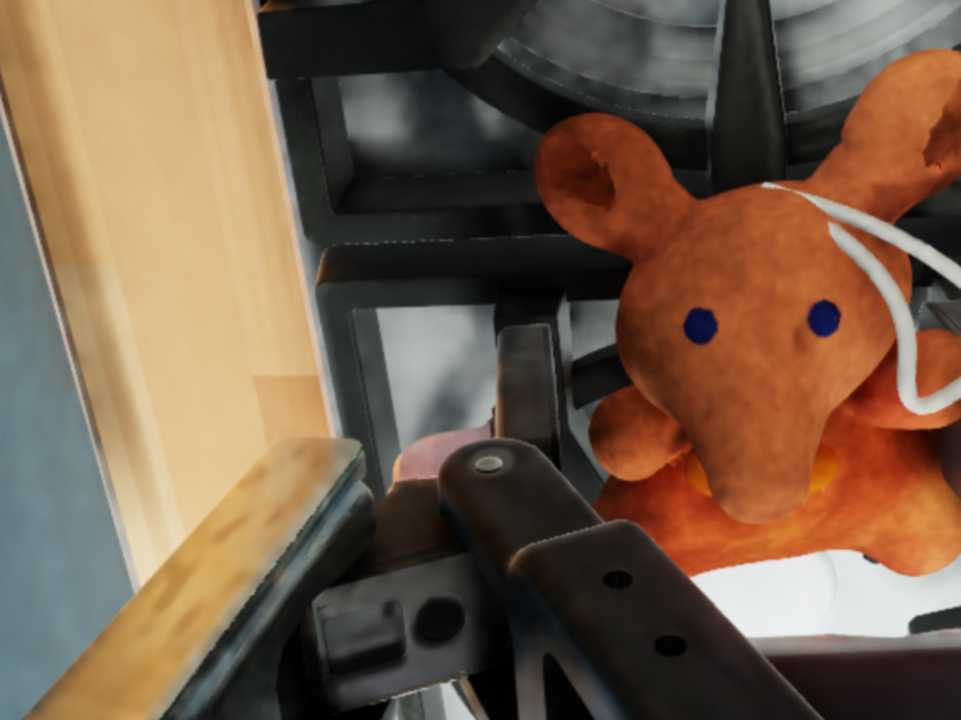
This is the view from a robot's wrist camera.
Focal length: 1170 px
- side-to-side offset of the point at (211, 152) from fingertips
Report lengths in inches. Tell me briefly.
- Maybe 3.4 inches to the left.
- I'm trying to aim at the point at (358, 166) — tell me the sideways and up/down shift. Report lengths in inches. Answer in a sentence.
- The offset is 2.2 inches to the left and 0.8 inches up.
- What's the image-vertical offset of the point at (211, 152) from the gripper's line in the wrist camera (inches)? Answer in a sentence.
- It's 0.7 inches up.
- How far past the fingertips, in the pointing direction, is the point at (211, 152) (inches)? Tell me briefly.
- 1.9 inches or so.
